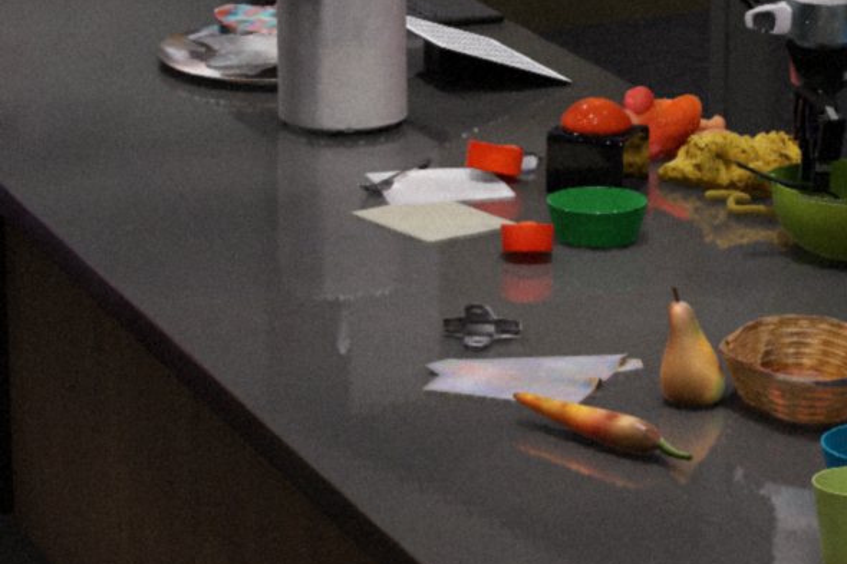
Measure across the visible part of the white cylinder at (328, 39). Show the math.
True size ≈ 16.9 cm
Endpoints: (277, 40), (405, 38)
Size in the image = √((405 - 277)² + (40 - 38)²) = 128 px
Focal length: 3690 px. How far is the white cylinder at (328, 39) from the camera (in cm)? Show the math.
Distance = focal length · true size / size in the image = 3690 · 16.9 / 128 = 487.2 cm
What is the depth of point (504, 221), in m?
4.449
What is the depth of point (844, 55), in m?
4.263
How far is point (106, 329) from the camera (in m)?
5.444
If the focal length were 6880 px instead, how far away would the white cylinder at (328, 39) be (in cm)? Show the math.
Distance = focal length · true size / size in the image = 6880 · 16.9 / 128 = 908.4 cm
